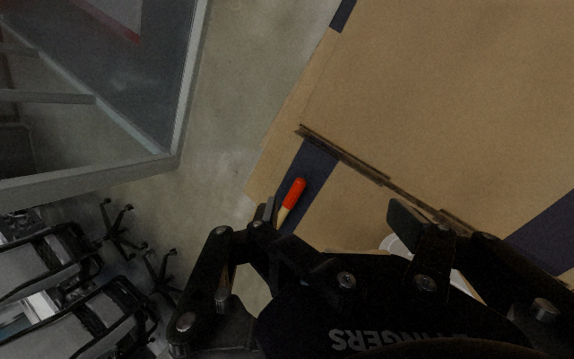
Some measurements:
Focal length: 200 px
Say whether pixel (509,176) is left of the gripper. no
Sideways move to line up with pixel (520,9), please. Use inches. right by 5.7in
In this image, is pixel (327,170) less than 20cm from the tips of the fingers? yes
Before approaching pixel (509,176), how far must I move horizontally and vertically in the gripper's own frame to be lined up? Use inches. right by 6.7in; up by 0.5in
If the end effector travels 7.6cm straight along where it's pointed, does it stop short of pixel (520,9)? no
